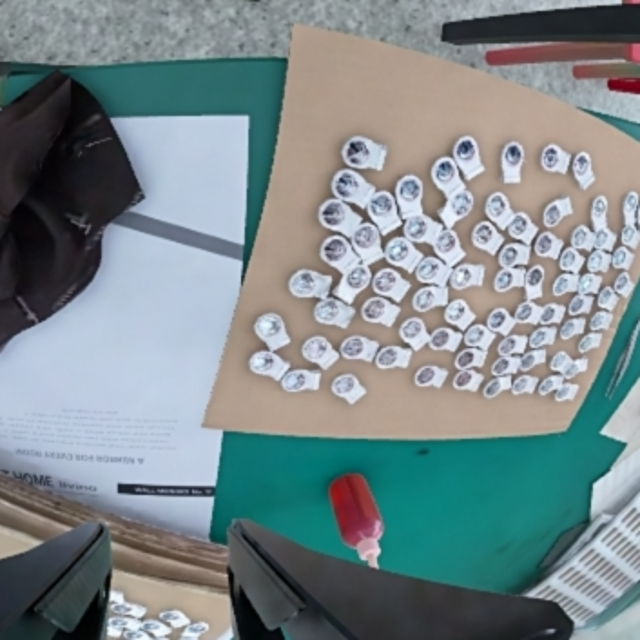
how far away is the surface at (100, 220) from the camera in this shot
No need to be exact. 28 cm.
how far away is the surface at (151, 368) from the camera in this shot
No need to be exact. 36 cm.
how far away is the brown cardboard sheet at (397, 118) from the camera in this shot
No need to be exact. 31 cm.
